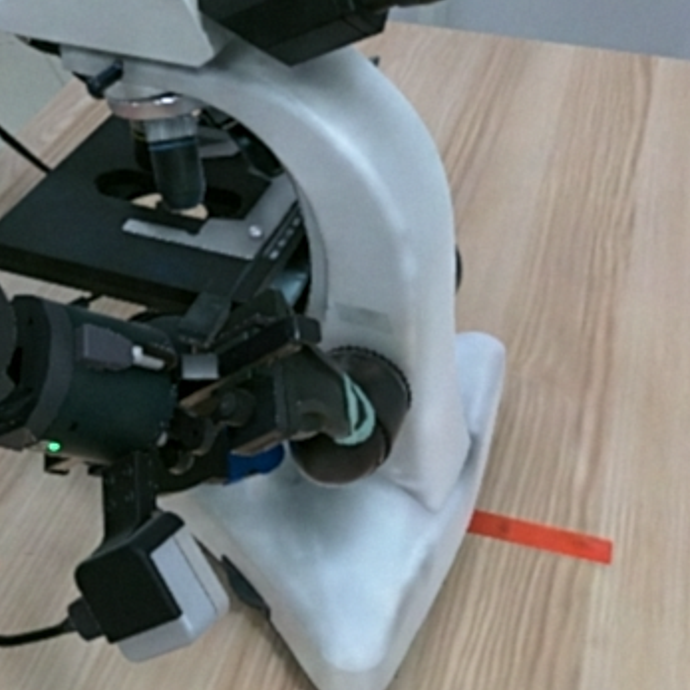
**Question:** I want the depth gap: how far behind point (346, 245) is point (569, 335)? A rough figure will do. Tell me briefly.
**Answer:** The front-to-back separation from point (346, 245) back to point (569, 335) is 29cm.

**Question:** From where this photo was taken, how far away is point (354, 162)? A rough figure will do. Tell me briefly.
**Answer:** The camera depth at point (354, 162) is 51cm.

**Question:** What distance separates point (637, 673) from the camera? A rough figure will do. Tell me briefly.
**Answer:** Measured from the camera, point (637, 673) is 61cm away.

